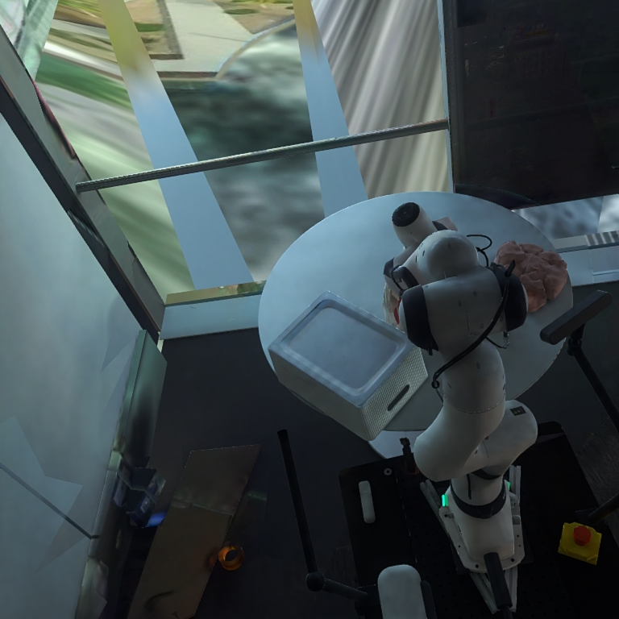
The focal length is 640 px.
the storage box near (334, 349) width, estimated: 0.40 meters
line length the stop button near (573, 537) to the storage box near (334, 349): 0.75 meters
